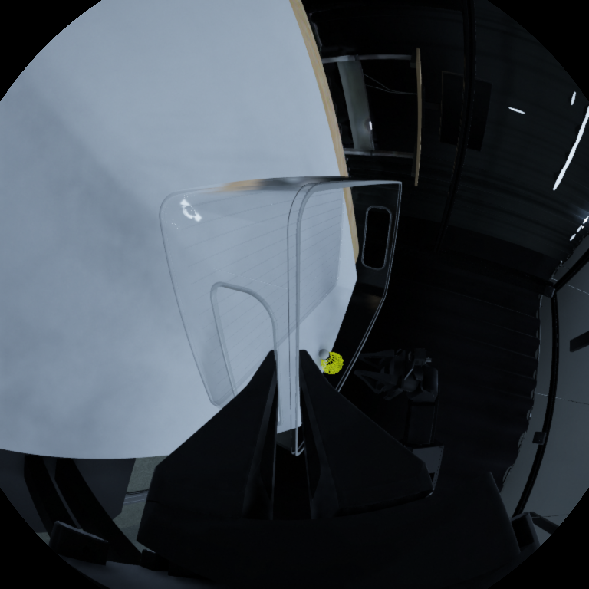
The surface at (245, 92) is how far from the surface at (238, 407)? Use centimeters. About 23.8 cm.
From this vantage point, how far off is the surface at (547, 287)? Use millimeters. About 952 mm.
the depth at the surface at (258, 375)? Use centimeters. About 7.9 cm.
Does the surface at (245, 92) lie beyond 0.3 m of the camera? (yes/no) No.
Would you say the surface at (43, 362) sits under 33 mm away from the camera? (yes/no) No.
